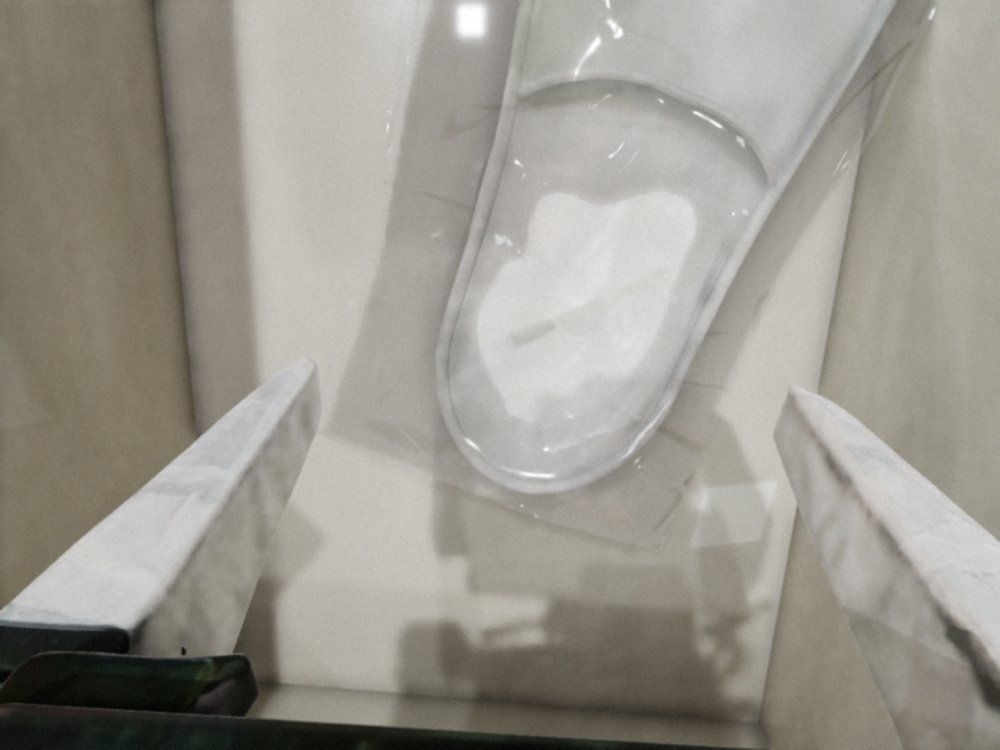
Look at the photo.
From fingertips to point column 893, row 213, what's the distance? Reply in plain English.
The gap from the gripper tips to point column 893, row 213 is around 6 inches.

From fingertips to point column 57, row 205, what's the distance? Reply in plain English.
The gap from the gripper tips to point column 57, row 205 is around 6 inches.

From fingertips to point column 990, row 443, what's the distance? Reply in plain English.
The gap from the gripper tips to point column 990, row 443 is around 4 inches.

